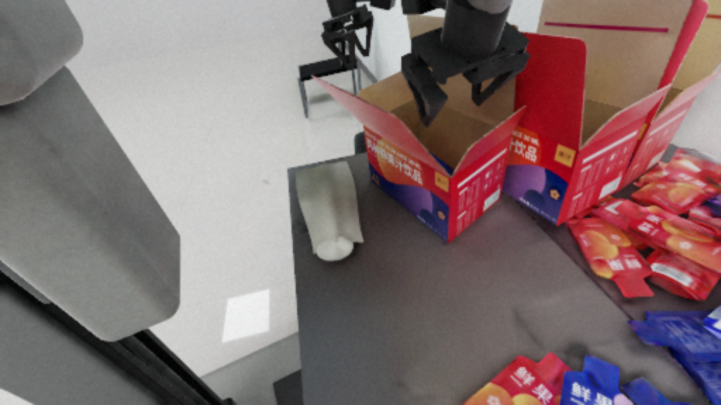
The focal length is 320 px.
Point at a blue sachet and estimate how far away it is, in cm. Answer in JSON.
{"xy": [673, 325], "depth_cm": 36.3}
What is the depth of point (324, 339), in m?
0.41
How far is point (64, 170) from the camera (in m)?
0.27
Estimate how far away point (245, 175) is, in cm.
217.5
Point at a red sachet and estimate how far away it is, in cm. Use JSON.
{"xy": [604, 249], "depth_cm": 45.2}
